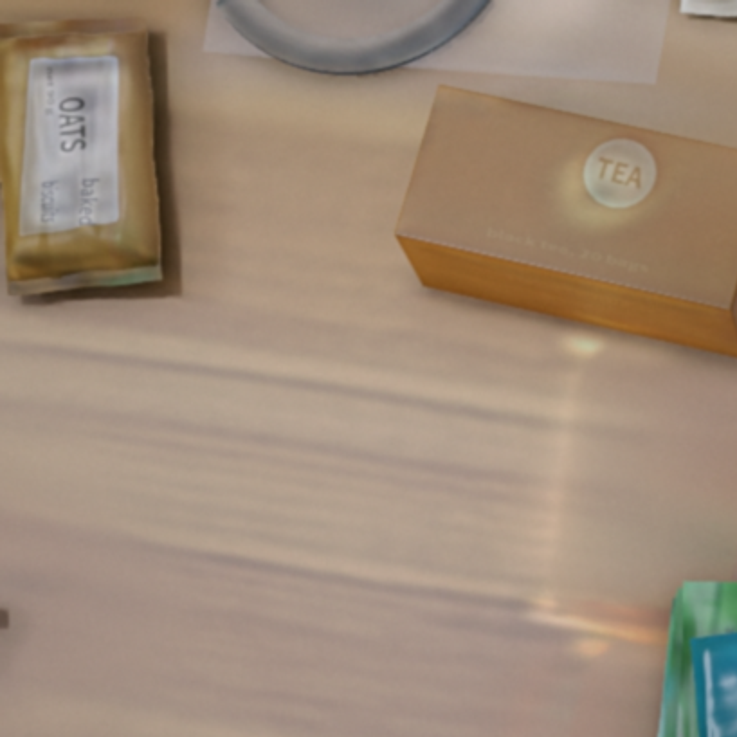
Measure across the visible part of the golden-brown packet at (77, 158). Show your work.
True span ≈ 12.5 cm
Opposite edges: (70, 20), (84, 286)
Span in the image = √((84 - 70)² + (286 - 20)²) = 266 px
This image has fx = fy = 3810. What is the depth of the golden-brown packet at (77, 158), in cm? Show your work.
Distance from the camera = focal length · true span / span in the image = 3810 · 12.5 / 266 = 179.0 cm
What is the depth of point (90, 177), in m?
1.680
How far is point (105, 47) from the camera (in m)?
1.696
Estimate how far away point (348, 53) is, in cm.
170.9
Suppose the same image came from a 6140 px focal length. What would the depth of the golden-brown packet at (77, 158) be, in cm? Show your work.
Distance from the camera = focal length · true span / span in the image = 6140 · 12.5 / 266 = 288.5 cm
